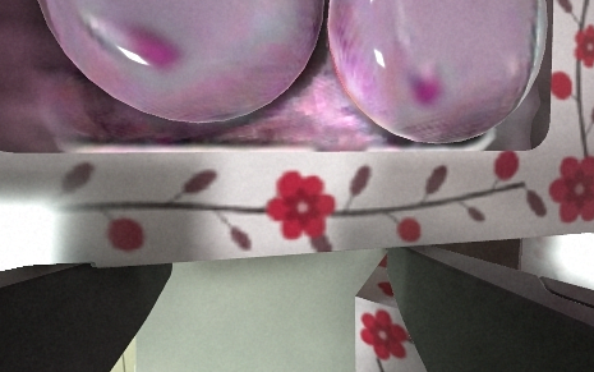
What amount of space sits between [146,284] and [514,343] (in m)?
0.070

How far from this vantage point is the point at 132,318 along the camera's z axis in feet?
0.216

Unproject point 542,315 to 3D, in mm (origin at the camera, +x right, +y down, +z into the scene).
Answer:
(27, 14, 32)

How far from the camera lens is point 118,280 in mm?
61

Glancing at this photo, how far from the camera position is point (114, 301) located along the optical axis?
0.060m

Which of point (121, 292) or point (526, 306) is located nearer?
point (526, 306)

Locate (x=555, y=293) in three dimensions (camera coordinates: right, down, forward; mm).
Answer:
(33, 13, 36)

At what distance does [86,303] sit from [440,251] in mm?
68

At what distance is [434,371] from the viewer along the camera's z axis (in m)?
0.056

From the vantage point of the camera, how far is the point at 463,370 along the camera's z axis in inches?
1.85

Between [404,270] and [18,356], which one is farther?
[404,270]

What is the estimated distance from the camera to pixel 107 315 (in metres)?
0.059

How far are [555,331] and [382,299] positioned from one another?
0.245ft

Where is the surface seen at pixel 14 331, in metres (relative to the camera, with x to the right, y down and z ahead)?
(-0.039, 0.020, 0.043)

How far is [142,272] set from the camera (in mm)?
68

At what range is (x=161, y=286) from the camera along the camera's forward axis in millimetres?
77

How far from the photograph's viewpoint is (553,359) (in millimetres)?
31

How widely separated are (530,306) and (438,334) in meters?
0.024

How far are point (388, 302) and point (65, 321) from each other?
87 millimetres

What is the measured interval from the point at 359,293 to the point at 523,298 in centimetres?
7.6

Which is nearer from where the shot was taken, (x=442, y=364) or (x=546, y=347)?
(x=546, y=347)
